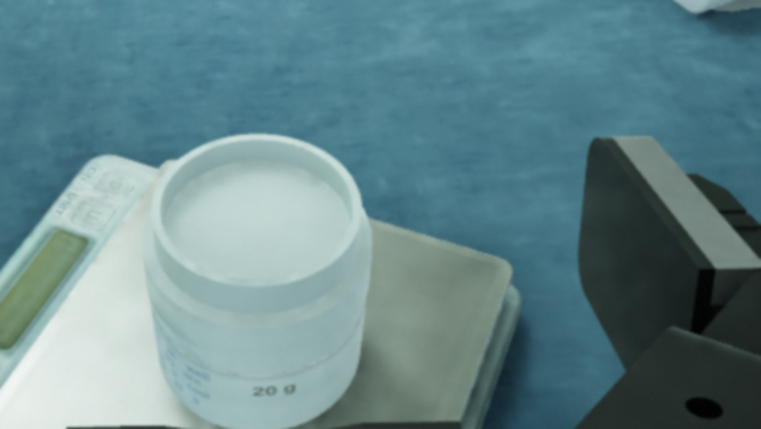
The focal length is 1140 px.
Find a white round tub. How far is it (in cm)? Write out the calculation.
Location: (212, 257)
Edge pixels: (145, 283), (368, 283)
Apparent size = 368 − 145 = 223 px
Actual size ≈ 4.6 cm
Depth = focal length × actual size / apparent size = 1140 × 4.6 / 223 = 23.5 cm
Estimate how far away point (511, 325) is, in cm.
28.6
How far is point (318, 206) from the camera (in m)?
0.245
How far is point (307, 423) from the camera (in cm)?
25.4
